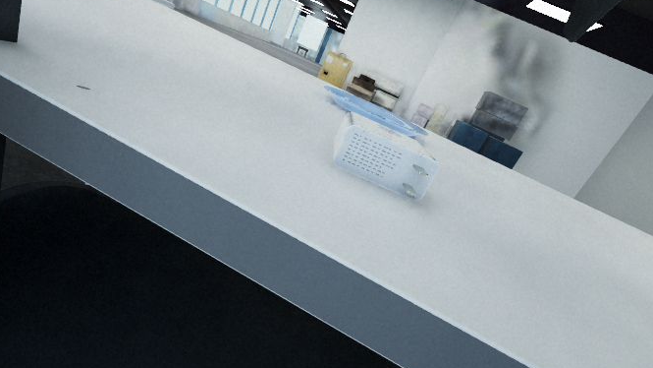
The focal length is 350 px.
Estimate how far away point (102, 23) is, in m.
0.326
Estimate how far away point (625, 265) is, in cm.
32.0
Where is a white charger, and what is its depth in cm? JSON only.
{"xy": [360, 139], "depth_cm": 20.5}
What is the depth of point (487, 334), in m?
0.112
